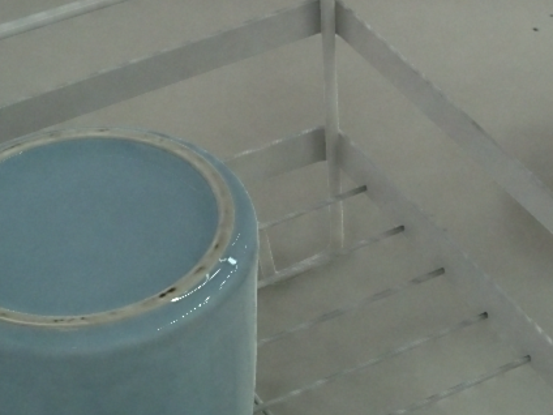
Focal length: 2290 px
<question>Depth comparison between the blue cup seen at [107, 376] and pixel [545, 273]: which is farther? Answer in a sentence.</question>
<answer>I think pixel [545, 273].</answer>
<question>Depth comparison between pixel [472, 127] and pixel [449, 175]: which is farther? Answer in a sentence.</question>
<answer>I think pixel [449, 175].</answer>
<question>Depth comparison between pixel [230, 136] and pixel [90, 371]: which is farther? Answer in a sentence.</question>
<answer>I think pixel [230, 136].</answer>
<question>Depth comparison between pixel [204, 390] and pixel [364, 229]: which is farther? Answer in a sentence.</question>
<answer>I think pixel [364, 229].</answer>
<question>Say how far the blue cup seen at [107, 376] is from pixel [472, 127]. Report lengths in mm. Tell me briefly.</question>
<answer>Around 164 millimeters, point to point.</answer>
<question>How much is the distance from pixel [449, 175] to pixel [230, 136]? Report lengths in mm. Tell me briefly.</question>
<answer>About 92 millimeters, straight-line.</answer>
<question>If you measured straight from pixel [90, 371] to pixel [204, 390] with a ruler, what would you get? Report lengths in mm. Tell me briefly.</question>
<answer>Estimated: 42 millimeters.</answer>
